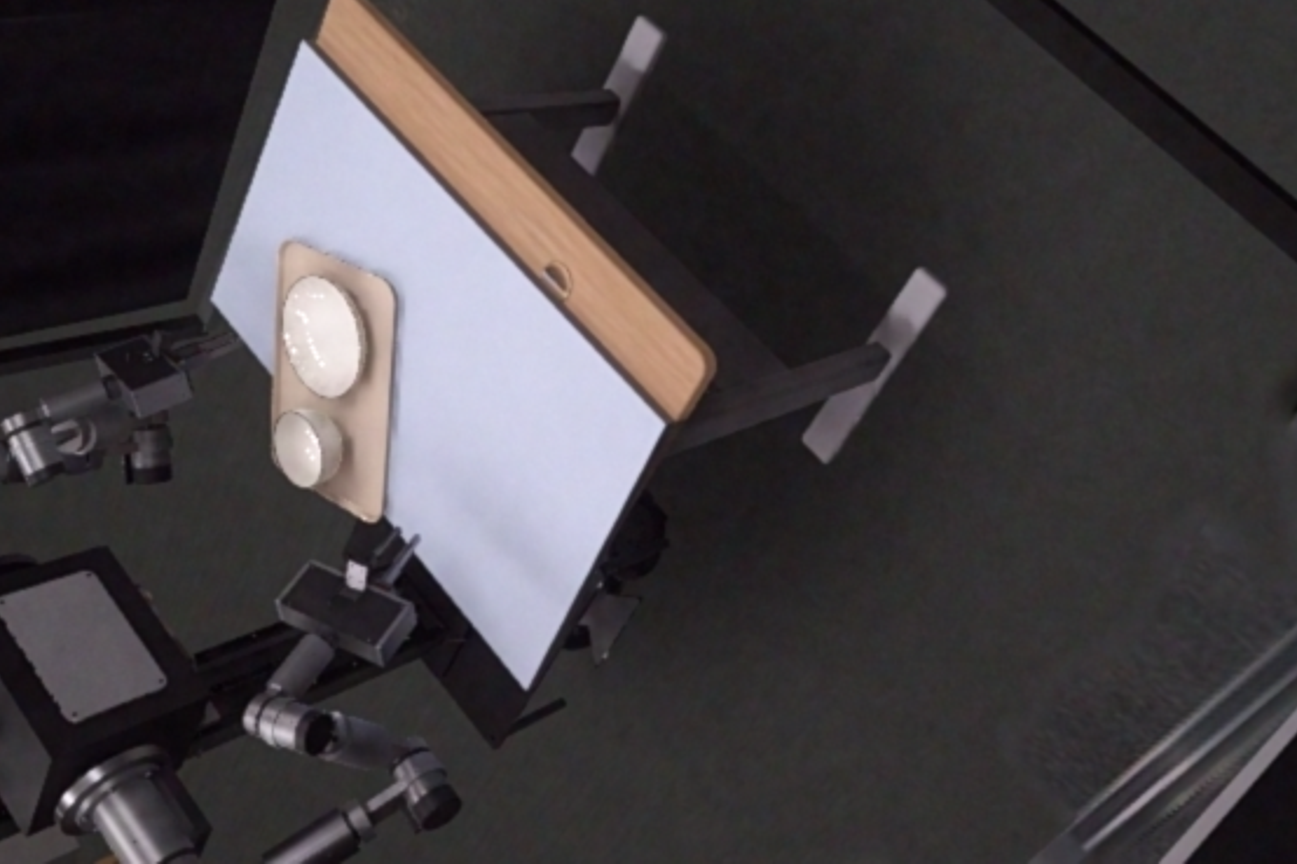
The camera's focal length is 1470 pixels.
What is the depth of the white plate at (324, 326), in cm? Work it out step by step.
True size ≈ 17.9 cm
Edge pixels: (323, 276), (323, 398)
Size in pixels = 398 − 276 = 122 px
Depth = focal length × true size ÷ size in pixels = 1470 × 17.9 ÷ 122 = 215.7 cm
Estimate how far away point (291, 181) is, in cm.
213.7
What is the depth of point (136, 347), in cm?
213.9
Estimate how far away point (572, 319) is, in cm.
183.7
